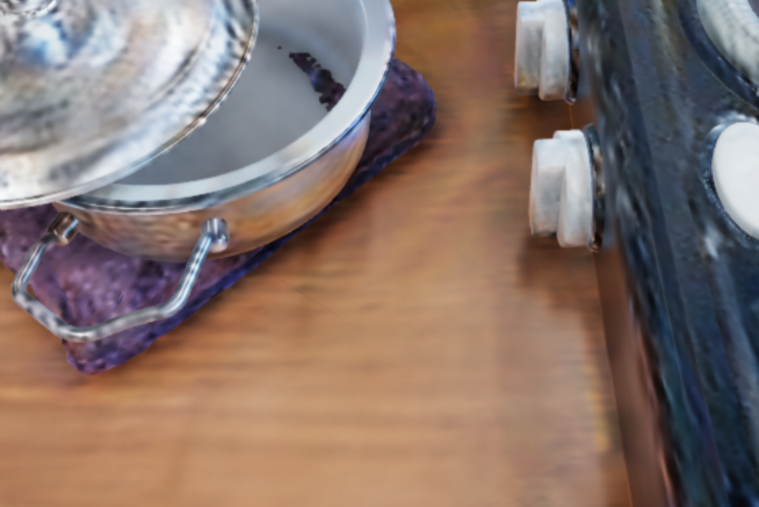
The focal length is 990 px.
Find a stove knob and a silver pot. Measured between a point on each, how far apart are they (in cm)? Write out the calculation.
Stove knob: pixel (570, 192), depth ≈ 22.5 cm
Silver pot: pixel (251, 178), depth ≈ 20.7 cm
Difference across the image ≈ 6.9 cm
Depth difference = 22.5 - 20.7 = 1.8 cm
Total distance = sqrt(difference across the image^2 + depth difference^2) = sqrt(6.9^2 + 1.8^2) = 7.1 cm
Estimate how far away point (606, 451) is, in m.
0.212
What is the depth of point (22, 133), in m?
0.204
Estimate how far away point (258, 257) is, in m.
0.243
